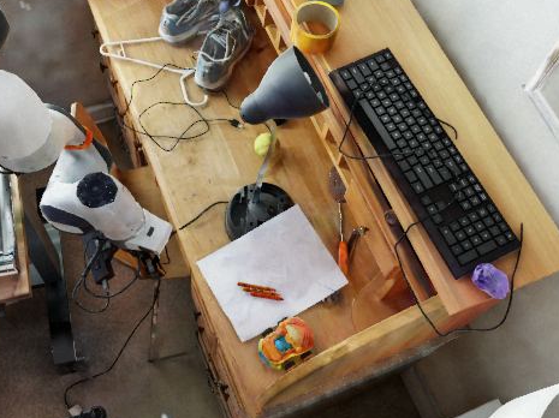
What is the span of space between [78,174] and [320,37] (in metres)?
0.513

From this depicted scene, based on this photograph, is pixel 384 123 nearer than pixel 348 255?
Yes

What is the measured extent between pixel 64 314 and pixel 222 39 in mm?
985

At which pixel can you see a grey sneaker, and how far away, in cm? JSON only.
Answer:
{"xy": [235, 30], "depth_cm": 170.5}

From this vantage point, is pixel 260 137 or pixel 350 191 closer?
pixel 350 191

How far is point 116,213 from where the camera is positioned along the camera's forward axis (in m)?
1.175

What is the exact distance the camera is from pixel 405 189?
3.763 ft

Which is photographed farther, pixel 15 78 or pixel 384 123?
pixel 384 123

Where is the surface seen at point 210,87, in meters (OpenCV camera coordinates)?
(-0.174, -0.310, 1.679)

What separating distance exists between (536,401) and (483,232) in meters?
0.284

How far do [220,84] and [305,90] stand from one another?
2.018ft

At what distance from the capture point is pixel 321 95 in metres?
1.221

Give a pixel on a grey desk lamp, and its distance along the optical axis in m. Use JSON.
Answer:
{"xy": [307, 96], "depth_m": 1.123}

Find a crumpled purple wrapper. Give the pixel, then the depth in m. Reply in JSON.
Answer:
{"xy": [486, 275], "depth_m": 1.063}

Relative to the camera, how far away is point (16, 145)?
962 millimetres

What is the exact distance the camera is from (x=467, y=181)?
45.33 inches

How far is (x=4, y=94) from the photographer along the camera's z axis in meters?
0.912

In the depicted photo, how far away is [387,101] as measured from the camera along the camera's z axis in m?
1.210

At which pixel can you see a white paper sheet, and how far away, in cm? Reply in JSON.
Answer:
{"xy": [284, 260], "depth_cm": 149.0}

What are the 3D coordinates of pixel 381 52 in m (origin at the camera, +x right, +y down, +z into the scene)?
(0.194, -0.297, 1.256)

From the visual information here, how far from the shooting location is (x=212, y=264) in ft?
4.956

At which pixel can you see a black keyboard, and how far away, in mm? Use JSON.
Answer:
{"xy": [462, 225], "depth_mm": 1120}
